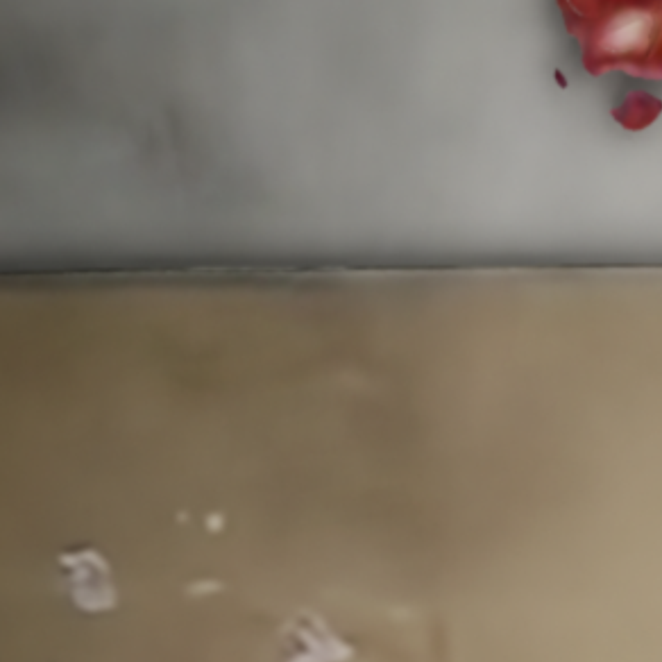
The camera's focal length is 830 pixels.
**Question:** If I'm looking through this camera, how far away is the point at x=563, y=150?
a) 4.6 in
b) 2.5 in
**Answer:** a)

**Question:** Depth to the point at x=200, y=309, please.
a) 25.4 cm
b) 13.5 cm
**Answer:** b)

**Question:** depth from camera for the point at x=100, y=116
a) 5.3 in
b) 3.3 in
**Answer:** a)

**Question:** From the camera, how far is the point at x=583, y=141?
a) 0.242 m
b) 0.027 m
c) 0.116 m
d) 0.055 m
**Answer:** c)

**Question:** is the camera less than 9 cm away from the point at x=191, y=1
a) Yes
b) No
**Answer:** b)

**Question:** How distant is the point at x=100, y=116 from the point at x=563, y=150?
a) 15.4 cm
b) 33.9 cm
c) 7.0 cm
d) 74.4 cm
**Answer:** c)

